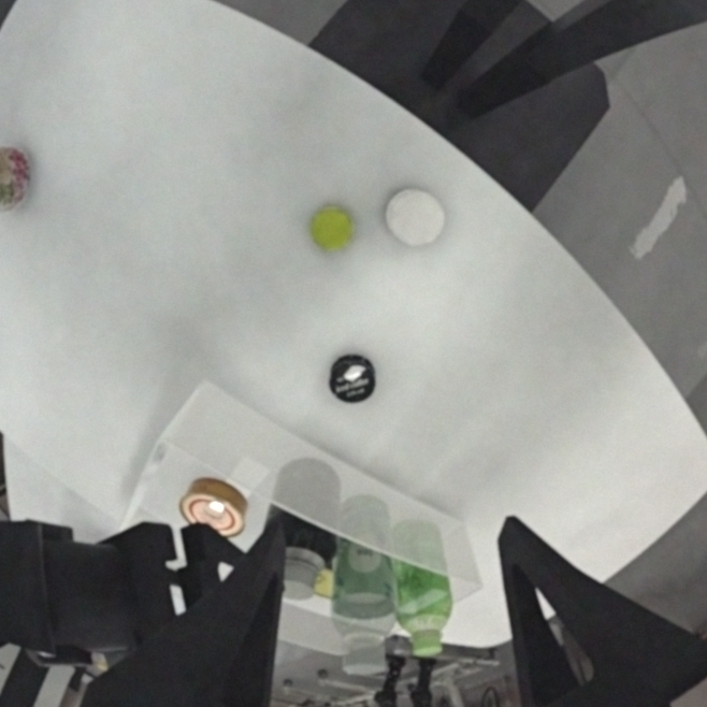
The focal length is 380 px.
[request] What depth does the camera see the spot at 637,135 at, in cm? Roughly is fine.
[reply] 80 cm.
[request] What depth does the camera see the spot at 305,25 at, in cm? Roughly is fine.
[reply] 73 cm.
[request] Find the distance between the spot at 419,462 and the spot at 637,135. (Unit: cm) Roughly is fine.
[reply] 122 cm.
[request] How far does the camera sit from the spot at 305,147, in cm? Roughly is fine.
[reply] 24 cm.
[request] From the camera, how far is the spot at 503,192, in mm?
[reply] 248 mm.
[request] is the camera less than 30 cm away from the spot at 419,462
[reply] Nope.
